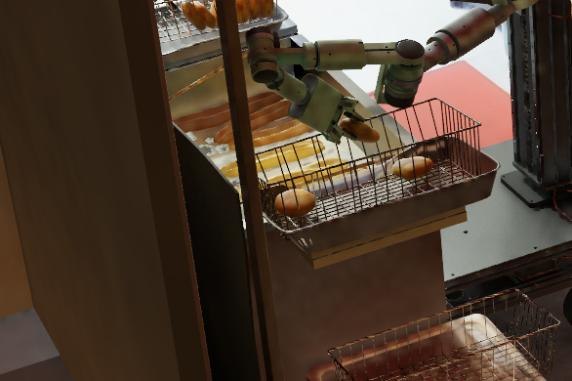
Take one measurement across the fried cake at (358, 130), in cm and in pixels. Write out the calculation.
Real size ~ 8.4 cm
Edges: (342, 119), (375, 141)
Size in the image = sqrt((375 - 342)**2 + (141 - 119)**2) = 40 px
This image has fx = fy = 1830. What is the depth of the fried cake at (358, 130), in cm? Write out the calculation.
Distance from the camera = focal length * real size / size in the image = 1830 * 8.4 / 40 = 384.3 cm
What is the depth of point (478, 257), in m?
4.510
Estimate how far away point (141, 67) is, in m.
3.302
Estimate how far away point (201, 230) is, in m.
4.022
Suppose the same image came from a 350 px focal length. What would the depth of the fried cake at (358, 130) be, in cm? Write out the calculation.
Distance from the camera = focal length * real size / size in the image = 350 * 8.4 / 40 = 73.5 cm
